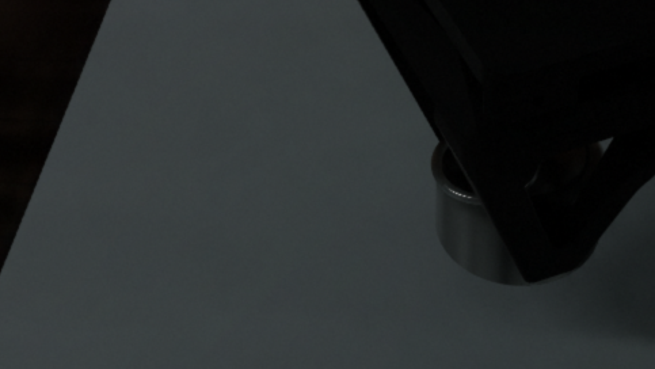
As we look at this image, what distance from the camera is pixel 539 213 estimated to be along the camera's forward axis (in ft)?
1.265

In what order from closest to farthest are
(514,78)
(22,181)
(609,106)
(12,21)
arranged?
(514,78) → (609,106) → (12,21) → (22,181)

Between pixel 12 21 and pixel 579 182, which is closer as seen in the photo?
pixel 579 182

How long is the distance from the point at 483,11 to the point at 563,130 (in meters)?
0.033

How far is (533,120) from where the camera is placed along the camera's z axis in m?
0.322

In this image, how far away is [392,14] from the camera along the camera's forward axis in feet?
1.153

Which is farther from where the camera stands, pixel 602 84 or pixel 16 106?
pixel 16 106

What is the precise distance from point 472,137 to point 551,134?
0.018 metres

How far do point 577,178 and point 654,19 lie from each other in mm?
87

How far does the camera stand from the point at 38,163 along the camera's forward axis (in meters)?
1.126

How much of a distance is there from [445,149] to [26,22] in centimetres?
68.9

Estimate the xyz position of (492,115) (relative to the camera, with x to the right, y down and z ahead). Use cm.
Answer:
(3.3, -1.4, 31.0)

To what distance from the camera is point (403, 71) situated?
39.6cm

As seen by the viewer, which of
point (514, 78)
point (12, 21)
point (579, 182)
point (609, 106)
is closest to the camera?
point (514, 78)

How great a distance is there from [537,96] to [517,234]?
6.9cm

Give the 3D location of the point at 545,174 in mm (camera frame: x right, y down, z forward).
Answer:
(55, -3, 390)

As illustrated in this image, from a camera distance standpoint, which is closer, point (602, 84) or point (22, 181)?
point (602, 84)

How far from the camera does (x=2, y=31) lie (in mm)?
1045

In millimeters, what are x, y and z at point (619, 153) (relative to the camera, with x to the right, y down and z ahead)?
(69, -7, 367)

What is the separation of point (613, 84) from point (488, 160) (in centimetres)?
3.2

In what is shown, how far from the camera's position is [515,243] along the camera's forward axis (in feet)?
1.227

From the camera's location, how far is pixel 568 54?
30.4cm

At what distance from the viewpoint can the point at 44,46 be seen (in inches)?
41.31
